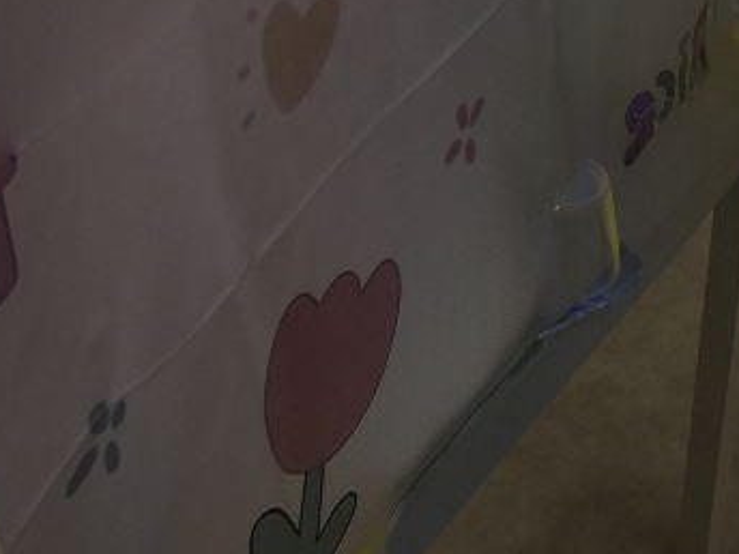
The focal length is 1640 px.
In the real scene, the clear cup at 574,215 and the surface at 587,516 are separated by 3.0 ft, point to point.
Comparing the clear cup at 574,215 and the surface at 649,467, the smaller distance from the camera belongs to the clear cup at 574,215.
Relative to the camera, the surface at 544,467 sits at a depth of 7.0 ft.
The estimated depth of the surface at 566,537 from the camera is 6.7 ft.
